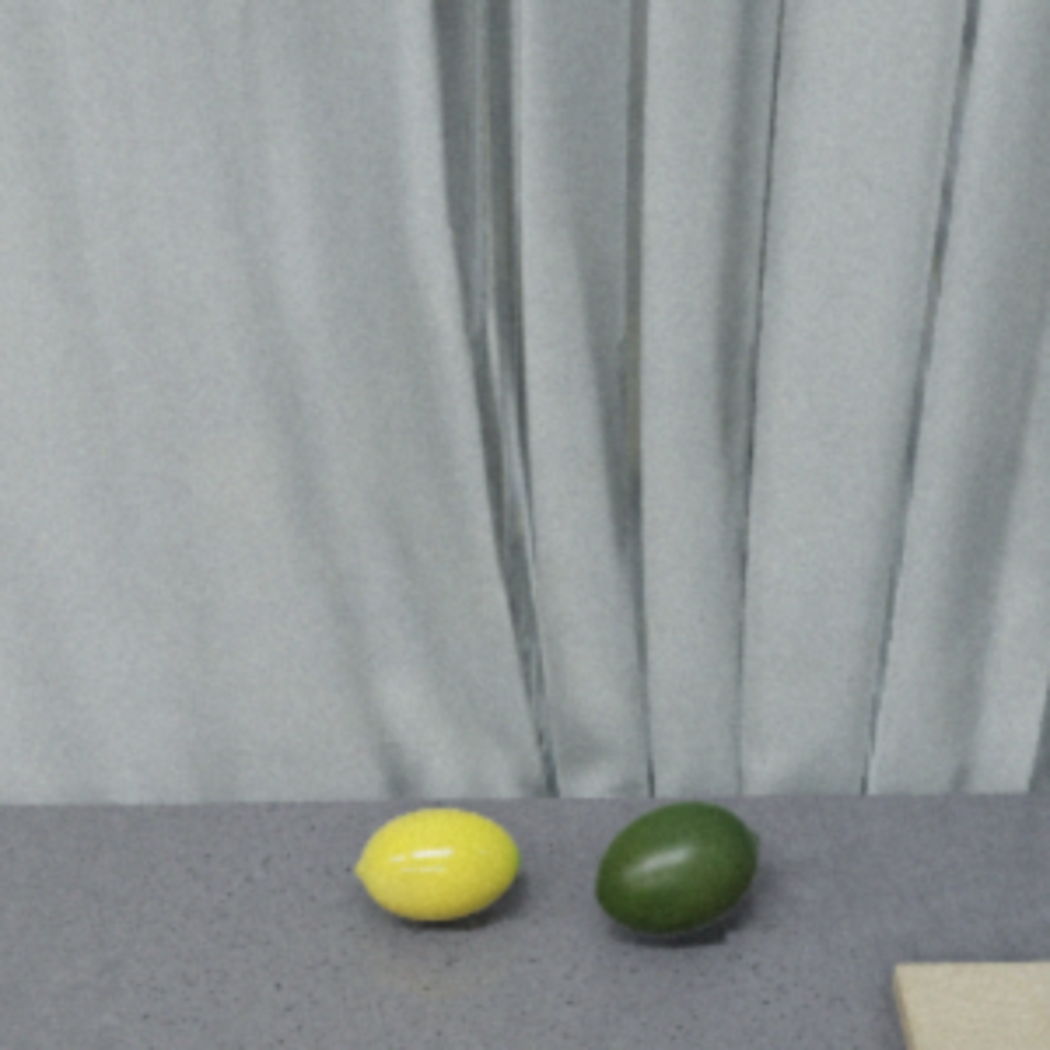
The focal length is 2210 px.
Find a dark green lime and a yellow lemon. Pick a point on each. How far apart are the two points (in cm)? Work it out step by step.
Dark green lime: at (659, 894), depth ≈ 109.2 cm
Yellow lemon: at (481, 855), depth ≈ 110.9 cm
Difference across the image ≈ 9.0 cm
Depth difference = 110.9 - 109.2 = 1.7 cm
Total distance = sqrt(difference across the image^2 + depth difference^2) = sqrt(9.0^2 + 1.7^2) = 9.2 cm
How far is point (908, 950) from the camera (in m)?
1.123
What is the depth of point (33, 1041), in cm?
106.9
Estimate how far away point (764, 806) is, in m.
1.212
